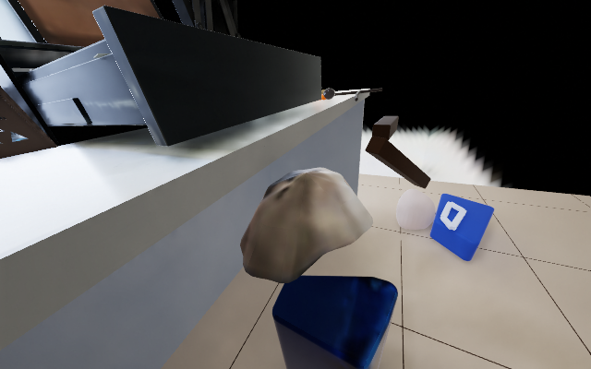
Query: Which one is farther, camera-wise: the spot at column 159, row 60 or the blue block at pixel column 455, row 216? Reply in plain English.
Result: I think the blue block at pixel column 455, row 216.
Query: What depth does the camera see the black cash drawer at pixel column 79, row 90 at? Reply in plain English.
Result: The camera is 14.7 cm from the black cash drawer at pixel column 79, row 90.
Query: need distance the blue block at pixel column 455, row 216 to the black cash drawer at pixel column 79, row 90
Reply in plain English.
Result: Straight line: 142.5 cm.
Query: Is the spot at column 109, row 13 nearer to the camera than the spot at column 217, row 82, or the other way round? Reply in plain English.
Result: The spot at column 109, row 13 sits closer.
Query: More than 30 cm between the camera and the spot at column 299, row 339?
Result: Yes.
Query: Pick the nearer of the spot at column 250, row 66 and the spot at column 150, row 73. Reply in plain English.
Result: Going with the spot at column 150, row 73.
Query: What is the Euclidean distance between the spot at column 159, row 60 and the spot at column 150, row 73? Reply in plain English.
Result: I'd say 1.0 cm.
